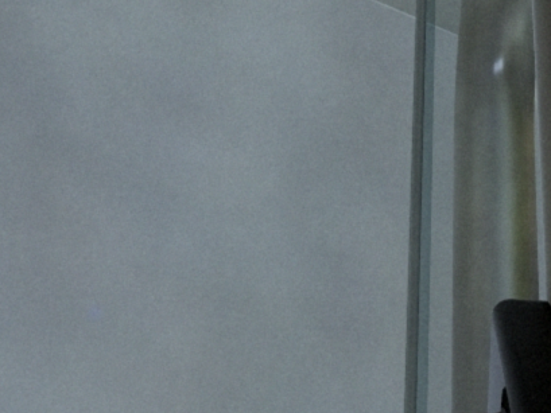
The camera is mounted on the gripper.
the depth at pixel column 543, row 406 in cm? Just the number. Answer: 13.9
Quick check: how far is pixel column 542, row 140 from pixel column 493, row 328 in cm? Just the number. Answer: 2.7
Tell me how far into the scene pixel column 542, row 140 sits, measured from the camera. Report lengths in cm. Just the number. Answer: 17.6
Depth reading at pixel column 493, row 328 in cm? Just the number. Answer: 16.5
If I'm looking through this camera, how far away is pixel column 540, row 41 in cm? Just the number. Answer: 18.3
Can you estimate how far pixel column 543, row 406 is from pixel column 540, row 41 in cm? Just the number. Answer: 6.2
